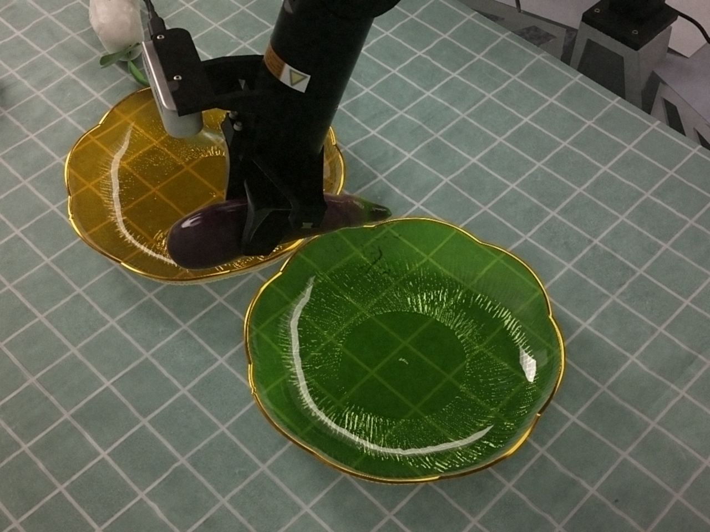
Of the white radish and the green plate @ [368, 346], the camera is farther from the white radish.
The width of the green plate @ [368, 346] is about 247mm.
